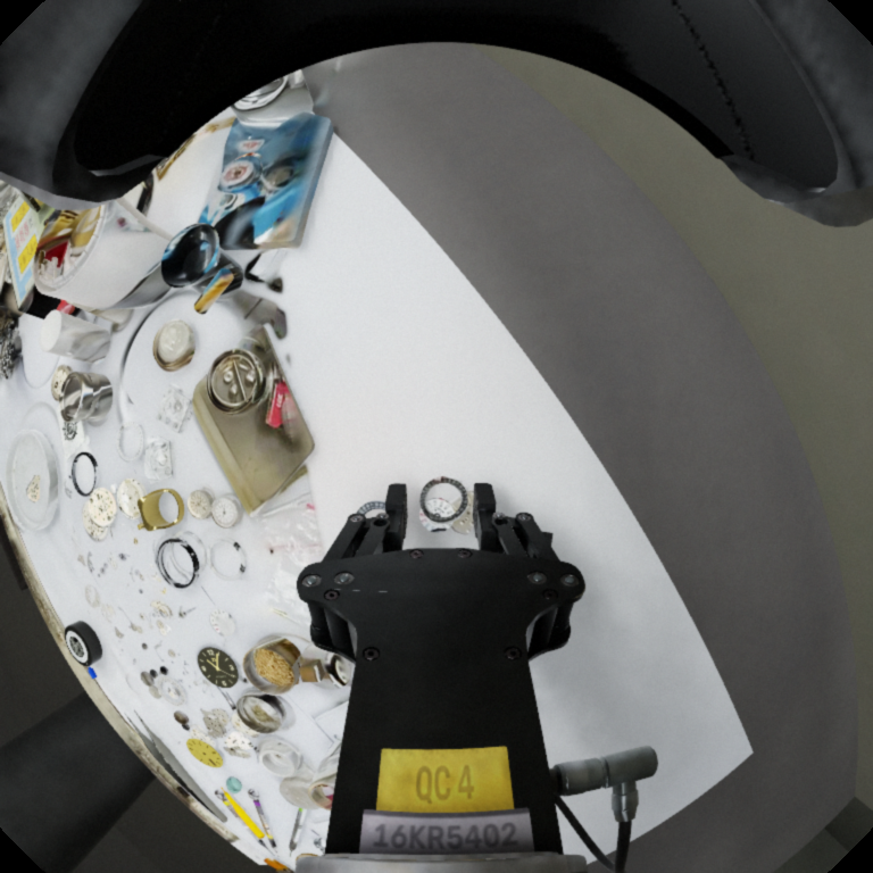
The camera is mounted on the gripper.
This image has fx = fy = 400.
Input: vertical offset, wrist-cam image, gripper line to the blue box seen at 280,197
No need to be exact.
Output: Up by 6 in
Input: Operator question: is the blue box seen at 280,197 on the right of the gripper? Yes or no?
Output: No
Input: How far should you strafe to line up with the translucent round dish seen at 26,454? No need to be exact.
Output: Left by 13 in
Input: hey which is nearer the gripper tips, the black date ring seen at 454,518 or the olive tray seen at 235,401?
Output: The black date ring
